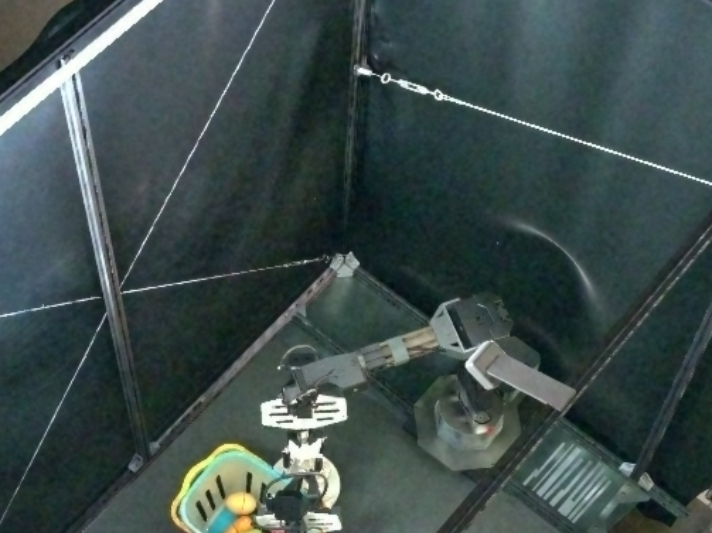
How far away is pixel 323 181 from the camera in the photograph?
2.924 metres

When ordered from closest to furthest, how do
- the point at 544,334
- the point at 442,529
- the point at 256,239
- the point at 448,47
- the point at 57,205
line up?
the point at 442,529, the point at 57,205, the point at 448,47, the point at 256,239, the point at 544,334

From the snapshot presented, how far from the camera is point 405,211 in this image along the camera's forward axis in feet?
9.597

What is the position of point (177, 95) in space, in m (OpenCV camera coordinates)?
(-0.259, -0.249, 2.256)

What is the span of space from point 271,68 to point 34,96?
625mm

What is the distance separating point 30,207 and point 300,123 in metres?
0.688

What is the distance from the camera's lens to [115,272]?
2.365m

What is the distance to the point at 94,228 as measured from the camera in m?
2.255

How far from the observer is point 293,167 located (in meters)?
2.765

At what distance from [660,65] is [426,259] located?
92.4cm

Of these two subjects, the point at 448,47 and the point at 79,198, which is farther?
the point at 448,47

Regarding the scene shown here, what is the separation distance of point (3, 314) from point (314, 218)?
0.910m

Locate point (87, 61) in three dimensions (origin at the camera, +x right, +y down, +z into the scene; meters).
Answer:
(-0.336, -0.256, 1.936)

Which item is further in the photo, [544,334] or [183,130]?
[544,334]

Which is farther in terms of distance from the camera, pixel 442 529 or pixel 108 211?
pixel 108 211

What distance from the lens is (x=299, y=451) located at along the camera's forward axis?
2.809 m

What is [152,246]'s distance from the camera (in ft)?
8.145

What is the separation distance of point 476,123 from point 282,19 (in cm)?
39.5

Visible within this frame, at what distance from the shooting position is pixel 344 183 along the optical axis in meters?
2.974

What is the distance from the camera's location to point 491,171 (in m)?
2.647

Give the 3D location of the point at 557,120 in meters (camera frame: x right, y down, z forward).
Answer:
(0.315, -0.229, 2.429)

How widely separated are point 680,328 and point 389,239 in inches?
27.07

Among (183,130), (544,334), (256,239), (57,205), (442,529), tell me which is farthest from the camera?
(544,334)
